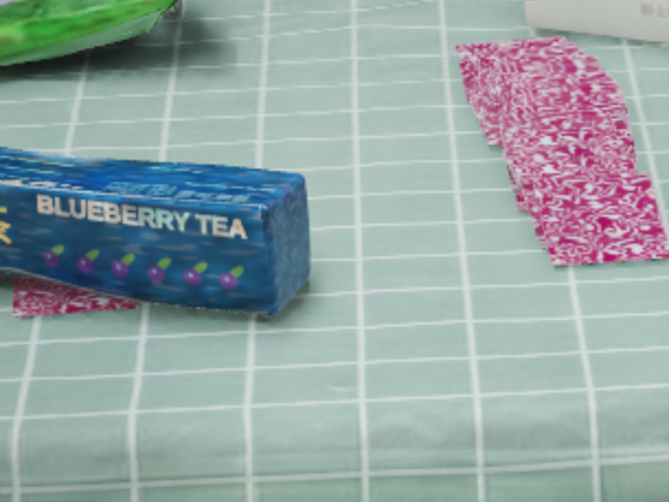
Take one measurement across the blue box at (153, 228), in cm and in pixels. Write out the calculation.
True size ≈ 6.5 cm
Edge pixels: (148, 302), (159, 162)
Size in pixels = √((159 − 148)² + (302 − 162)²) = 140 px
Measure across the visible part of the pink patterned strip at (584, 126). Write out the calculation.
True size ≈ 6.5 cm
Edge pixels: (500, 126), (631, 126)
Size in pixels = 631 − 500 = 131 px
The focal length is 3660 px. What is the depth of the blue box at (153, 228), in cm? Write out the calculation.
Depth = focal length × true size / size in pixels = 3660 × 6.5 / 140 = 169.9 cm
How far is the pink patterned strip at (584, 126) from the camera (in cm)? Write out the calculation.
Depth = focal length × true size / size in pixels = 3660 × 6.5 / 131 = 181.6 cm
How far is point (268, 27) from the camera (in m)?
1.976
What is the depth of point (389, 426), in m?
1.517
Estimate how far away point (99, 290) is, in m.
1.636
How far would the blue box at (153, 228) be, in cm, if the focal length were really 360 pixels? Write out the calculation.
Depth = focal length × true size / size in pixels = 360 × 6.5 / 140 = 16.7 cm
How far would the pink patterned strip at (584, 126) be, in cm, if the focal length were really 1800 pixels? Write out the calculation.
Depth = focal length × true size / size in pixels = 1800 × 6.5 / 131 = 89.3 cm
